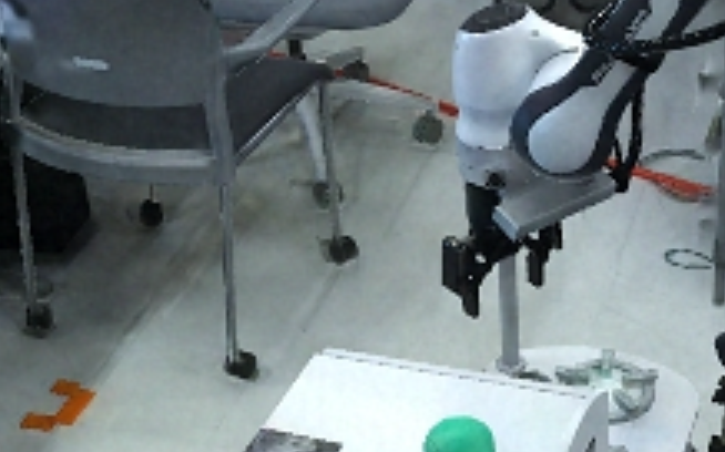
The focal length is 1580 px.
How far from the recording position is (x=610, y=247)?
3.298m

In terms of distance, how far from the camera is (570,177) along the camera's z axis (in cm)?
154.3

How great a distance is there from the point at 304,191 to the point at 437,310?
1.918ft

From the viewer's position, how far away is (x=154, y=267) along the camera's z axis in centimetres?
336.5

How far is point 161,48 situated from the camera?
2728 mm

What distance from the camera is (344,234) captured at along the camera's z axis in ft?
11.228

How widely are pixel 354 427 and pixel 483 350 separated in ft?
4.958

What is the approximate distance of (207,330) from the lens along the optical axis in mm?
3146

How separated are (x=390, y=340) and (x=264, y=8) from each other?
796 mm

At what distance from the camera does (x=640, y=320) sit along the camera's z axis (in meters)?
3.068

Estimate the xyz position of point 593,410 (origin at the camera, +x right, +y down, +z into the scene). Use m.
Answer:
(0.215, 0.172, 1.476)

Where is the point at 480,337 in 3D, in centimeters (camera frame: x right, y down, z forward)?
(22.8, 21.6, 305.9)

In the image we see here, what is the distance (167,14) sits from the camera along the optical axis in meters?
2.682

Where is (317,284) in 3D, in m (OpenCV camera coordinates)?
(-0.093, 0.120, 3.262)

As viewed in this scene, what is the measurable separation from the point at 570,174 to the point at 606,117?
6.7 cm

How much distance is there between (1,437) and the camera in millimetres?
2896

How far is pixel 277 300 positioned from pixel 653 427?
1.266 m

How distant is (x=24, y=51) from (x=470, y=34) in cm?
148.4
